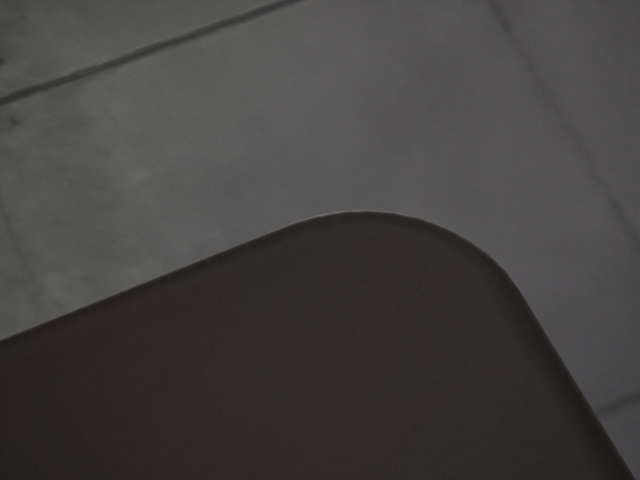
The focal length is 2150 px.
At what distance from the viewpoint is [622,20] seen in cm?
154.5

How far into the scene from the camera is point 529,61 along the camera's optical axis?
152.7cm

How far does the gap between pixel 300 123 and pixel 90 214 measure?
0.527 ft

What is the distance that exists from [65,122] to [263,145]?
0.14 meters

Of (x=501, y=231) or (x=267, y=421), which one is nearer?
(x=267, y=421)

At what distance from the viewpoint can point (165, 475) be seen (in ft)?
1.77

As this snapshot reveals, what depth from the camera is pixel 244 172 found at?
1479 mm

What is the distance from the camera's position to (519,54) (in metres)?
1.53

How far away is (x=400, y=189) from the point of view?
1468mm

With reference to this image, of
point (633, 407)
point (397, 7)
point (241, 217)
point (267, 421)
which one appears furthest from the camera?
point (397, 7)

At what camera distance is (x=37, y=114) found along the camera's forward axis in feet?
4.96

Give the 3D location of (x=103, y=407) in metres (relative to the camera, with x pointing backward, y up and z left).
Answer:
(-0.550, -0.043, 0.055)

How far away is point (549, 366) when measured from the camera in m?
0.56

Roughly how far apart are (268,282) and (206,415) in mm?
43

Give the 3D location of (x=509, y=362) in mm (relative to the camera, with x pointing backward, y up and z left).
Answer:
(-554, -32, -49)

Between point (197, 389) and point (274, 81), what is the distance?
981mm

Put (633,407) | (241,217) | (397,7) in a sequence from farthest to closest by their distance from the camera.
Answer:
(397,7), (241,217), (633,407)

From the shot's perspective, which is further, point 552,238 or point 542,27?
point 542,27

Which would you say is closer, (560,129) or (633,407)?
(633,407)

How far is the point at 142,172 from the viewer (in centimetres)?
148.0

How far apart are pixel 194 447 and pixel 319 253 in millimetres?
66

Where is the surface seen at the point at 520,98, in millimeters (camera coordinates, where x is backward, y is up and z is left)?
(-1508, 99, -140)

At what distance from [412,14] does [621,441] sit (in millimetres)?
370
